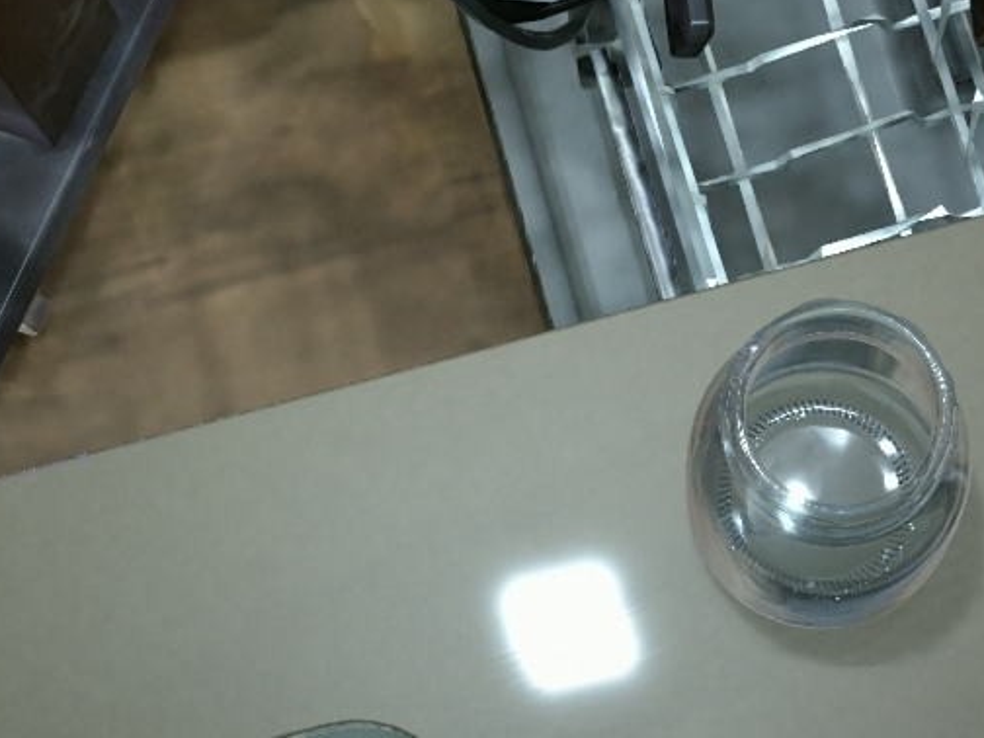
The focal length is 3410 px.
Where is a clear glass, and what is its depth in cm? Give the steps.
Position in the image: (836, 512)
Endpoints: (685, 463), (972, 463)
Apparent span = 972 − 685 = 287 px
Physical span ≈ 7.5 cm
Depth = focal length × physical span ÷ apparent span = 3410 × 7.5 ÷ 287 = 89.1 cm
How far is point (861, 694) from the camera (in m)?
0.979
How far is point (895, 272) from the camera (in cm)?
100.3
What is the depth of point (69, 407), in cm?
194.6
